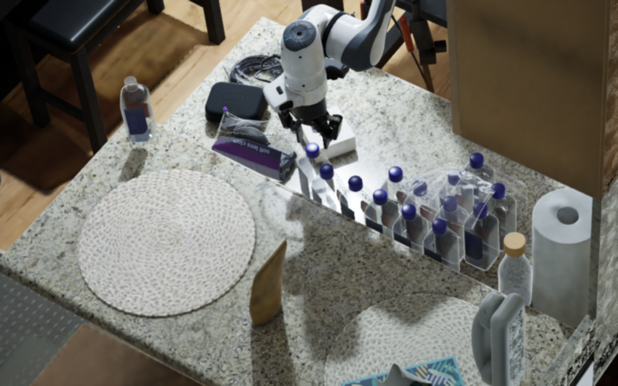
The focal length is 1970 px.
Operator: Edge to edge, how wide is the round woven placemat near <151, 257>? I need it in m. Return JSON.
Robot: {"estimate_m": 0.38}
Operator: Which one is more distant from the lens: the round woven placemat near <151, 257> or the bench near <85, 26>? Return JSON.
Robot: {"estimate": "bench"}
